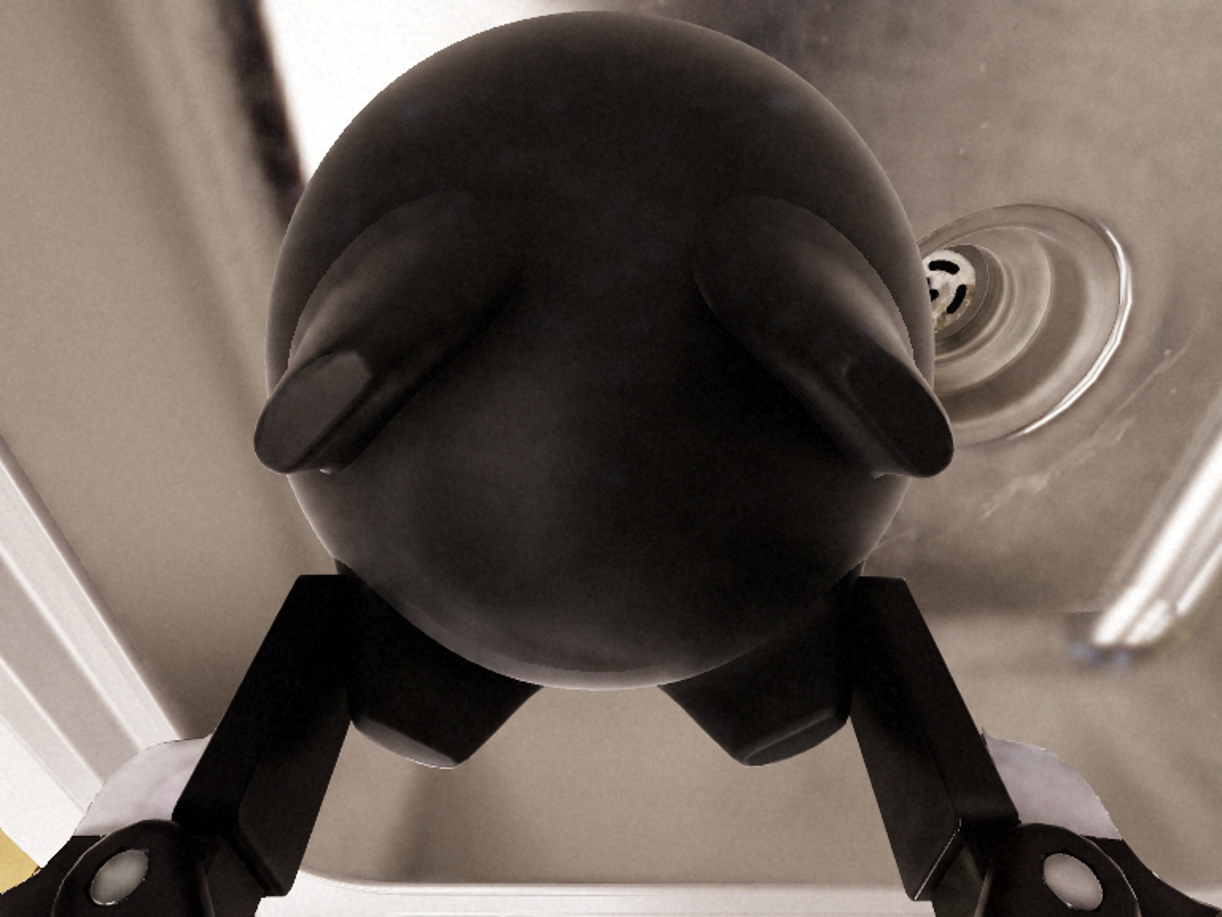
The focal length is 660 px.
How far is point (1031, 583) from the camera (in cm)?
33.5
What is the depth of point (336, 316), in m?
0.07
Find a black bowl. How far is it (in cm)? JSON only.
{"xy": [656, 260], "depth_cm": 7.4}
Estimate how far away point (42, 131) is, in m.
0.15
